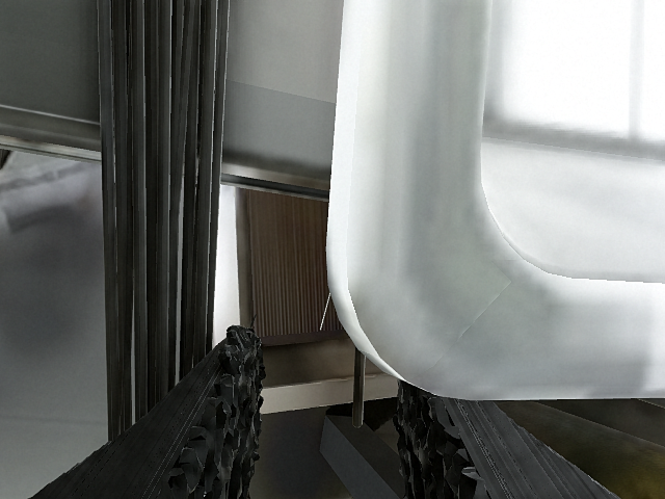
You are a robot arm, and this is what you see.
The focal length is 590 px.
**Can you measure point column 621, row 484 to the dark rod seen at column 358, row 375?**
502 mm.

**Distance of point column 107, row 349 relative to point column 490, row 414?**
62 mm.

**Along the viewing direction, how far away is the dark rod seen at column 358, row 375?**
111 mm.

**Measure the straight-line distance from point column 586, row 466 to point column 264, row 109.**
564 mm.

**Please tell me whether point column 264, row 109 or point column 586, row 466 is farther from the camera.**
Point column 586, row 466.

